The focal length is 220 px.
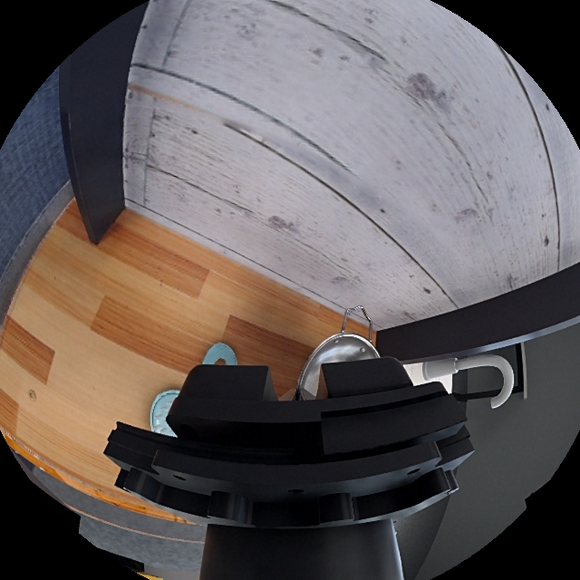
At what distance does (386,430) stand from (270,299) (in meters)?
0.19

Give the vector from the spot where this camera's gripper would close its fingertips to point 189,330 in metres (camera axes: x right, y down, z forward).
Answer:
(-0.086, -0.042, 0.015)

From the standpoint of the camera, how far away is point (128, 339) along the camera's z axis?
0.442 feet

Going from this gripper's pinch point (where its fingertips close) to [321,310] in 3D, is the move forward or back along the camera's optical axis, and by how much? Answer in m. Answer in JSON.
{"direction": "forward", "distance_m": 0.093}

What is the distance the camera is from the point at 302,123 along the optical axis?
3.28 inches

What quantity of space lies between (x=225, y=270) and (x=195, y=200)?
0.07 m

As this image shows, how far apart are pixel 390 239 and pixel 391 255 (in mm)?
17

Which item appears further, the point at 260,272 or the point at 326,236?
the point at 260,272

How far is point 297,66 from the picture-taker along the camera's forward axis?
0.190 ft

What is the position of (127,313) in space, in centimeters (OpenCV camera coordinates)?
(-12.6, 1.8, 14.0)

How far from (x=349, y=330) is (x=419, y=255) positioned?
0.14 metres

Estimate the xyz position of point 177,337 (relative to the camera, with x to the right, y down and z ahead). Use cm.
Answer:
(-8.9, 3.7, 15.7)

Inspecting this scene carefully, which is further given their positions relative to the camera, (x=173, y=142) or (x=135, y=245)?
(x=135, y=245)

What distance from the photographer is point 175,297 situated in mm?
165

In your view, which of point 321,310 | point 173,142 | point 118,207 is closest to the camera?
point 173,142

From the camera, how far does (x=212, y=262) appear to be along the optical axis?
19.2 centimetres

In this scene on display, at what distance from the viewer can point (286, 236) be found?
0.521 feet

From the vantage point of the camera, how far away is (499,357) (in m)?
0.22

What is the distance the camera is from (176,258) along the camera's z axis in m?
0.17

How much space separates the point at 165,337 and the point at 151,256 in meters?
0.07

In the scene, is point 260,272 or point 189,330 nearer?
point 189,330

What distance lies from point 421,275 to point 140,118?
23.1 centimetres

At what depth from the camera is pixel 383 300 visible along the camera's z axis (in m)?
0.21

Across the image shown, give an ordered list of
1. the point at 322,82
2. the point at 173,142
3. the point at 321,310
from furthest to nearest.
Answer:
the point at 321,310, the point at 173,142, the point at 322,82

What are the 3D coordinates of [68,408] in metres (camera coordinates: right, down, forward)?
(-0.165, 0.088, 0.088)

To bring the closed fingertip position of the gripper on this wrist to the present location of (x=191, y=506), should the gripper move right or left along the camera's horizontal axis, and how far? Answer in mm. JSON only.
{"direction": "left", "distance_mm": 25}

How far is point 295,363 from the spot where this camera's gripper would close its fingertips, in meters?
0.06
